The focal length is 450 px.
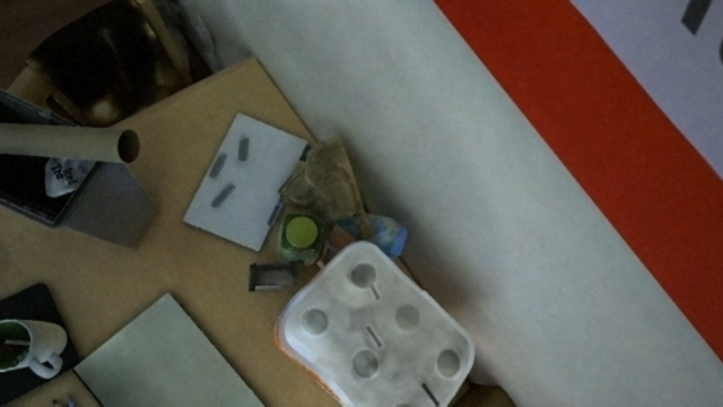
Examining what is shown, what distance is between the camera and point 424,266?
97.8 centimetres

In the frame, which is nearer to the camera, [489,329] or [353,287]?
[353,287]

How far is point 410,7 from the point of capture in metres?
0.519

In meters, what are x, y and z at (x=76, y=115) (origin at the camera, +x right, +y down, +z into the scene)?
(-0.713, -0.219, 1.117)

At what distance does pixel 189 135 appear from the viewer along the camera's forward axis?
1079 mm

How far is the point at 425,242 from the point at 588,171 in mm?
486

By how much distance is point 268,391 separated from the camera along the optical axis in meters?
0.964

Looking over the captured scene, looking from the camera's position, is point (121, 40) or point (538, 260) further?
point (121, 40)

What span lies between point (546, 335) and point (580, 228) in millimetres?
270

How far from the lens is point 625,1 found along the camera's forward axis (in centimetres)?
31.2

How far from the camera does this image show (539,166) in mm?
487

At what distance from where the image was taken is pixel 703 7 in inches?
10.78

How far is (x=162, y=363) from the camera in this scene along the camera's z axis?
3.034 feet

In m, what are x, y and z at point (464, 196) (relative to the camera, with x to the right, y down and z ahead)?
(0.152, -0.011, 0.659)

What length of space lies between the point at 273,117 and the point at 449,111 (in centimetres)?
65.7

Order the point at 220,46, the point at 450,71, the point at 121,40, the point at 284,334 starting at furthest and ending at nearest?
the point at 220,46
the point at 121,40
the point at 284,334
the point at 450,71

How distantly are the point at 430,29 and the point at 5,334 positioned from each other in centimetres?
90.6
